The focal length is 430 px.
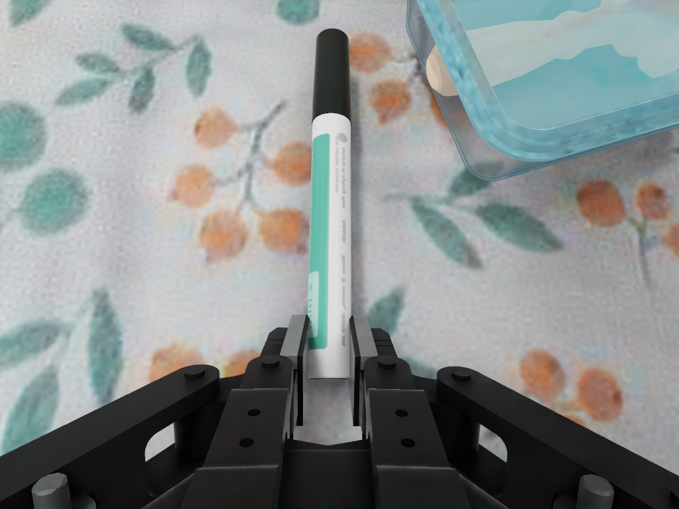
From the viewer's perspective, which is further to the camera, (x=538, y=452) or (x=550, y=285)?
(x=550, y=285)

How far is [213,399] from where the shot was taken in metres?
0.105

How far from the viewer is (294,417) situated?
0.378 ft

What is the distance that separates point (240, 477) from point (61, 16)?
242mm

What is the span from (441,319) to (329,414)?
0.059m

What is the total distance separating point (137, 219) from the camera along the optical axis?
185 millimetres

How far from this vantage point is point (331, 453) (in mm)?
80

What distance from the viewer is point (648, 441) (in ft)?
0.550

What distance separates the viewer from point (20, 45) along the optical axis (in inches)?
8.06

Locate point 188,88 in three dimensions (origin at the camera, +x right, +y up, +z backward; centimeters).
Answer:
(-7.1, 7.8, -20.1)

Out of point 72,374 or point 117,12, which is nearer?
point 72,374

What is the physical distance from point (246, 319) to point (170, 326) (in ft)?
0.100

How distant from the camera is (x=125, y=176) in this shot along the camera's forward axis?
189 mm

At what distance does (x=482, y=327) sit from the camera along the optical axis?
177mm

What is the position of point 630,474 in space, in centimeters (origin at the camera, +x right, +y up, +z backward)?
(5.1, -3.8, -7.4)

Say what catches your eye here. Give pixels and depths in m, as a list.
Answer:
- black capped marker [337,254]: 0.152 m

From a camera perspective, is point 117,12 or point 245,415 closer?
point 245,415

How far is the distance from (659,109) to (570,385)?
10.7cm
